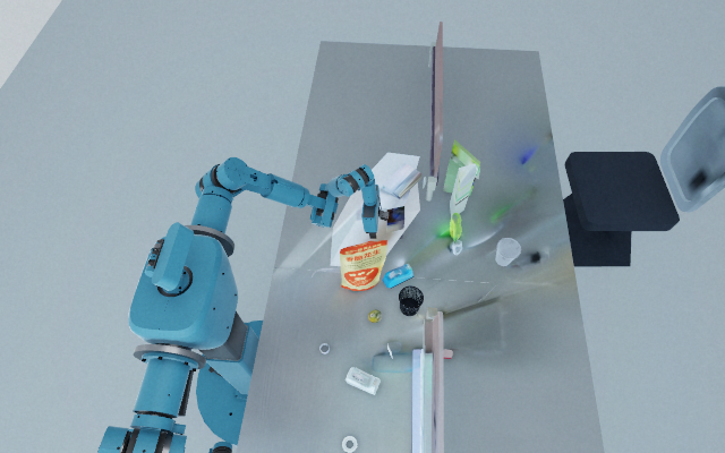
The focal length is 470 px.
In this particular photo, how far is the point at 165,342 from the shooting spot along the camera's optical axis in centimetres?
116.1

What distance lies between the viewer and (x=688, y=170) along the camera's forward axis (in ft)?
7.55

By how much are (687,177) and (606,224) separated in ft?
1.50

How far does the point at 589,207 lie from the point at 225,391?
1.95 m

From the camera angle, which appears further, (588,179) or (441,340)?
(588,179)

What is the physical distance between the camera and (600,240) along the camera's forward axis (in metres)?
2.71

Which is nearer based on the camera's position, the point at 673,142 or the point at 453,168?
the point at 453,168

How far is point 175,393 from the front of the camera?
44.34 inches

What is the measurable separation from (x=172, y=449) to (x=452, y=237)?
1.26 m

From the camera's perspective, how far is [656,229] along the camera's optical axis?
234.8cm

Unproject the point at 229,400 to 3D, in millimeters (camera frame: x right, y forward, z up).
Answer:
(-584, 2056, -763)

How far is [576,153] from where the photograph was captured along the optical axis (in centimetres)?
253.9

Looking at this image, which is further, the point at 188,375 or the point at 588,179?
the point at 588,179

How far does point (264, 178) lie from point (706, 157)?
203.7cm

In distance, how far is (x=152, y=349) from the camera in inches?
44.13

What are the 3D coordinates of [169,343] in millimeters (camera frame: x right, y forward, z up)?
(-483, 1171, -293)

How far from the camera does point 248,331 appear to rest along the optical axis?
164.0 centimetres
